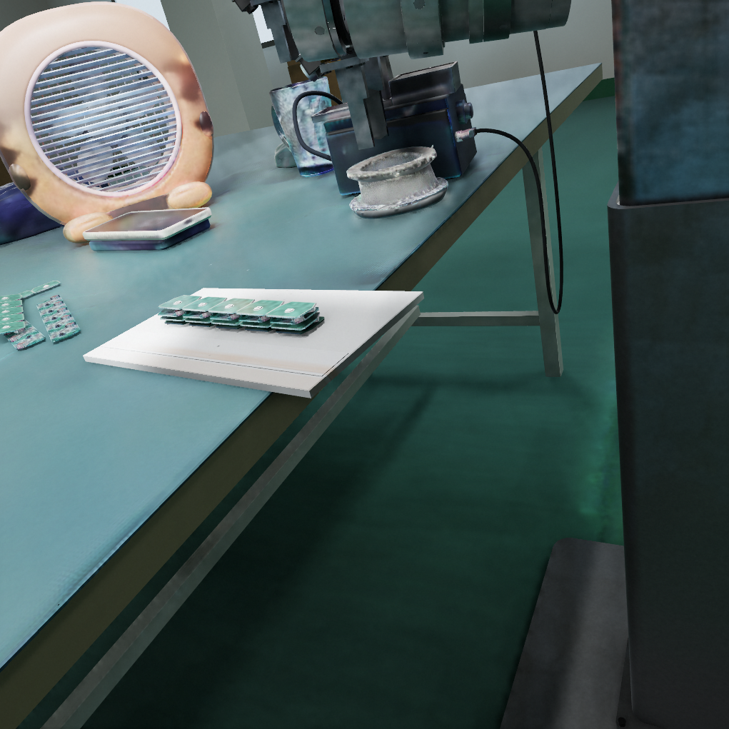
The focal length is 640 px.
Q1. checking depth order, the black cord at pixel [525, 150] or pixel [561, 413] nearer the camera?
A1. the black cord at pixel [525, 150]

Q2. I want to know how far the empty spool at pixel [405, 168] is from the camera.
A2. about 62.2 centimeters

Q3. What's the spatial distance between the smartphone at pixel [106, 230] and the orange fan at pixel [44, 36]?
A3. about 24.7 centimeters

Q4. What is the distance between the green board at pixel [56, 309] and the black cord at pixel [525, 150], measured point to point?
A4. about 49.9 centimeters

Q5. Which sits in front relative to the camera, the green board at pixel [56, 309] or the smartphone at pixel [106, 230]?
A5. the green board

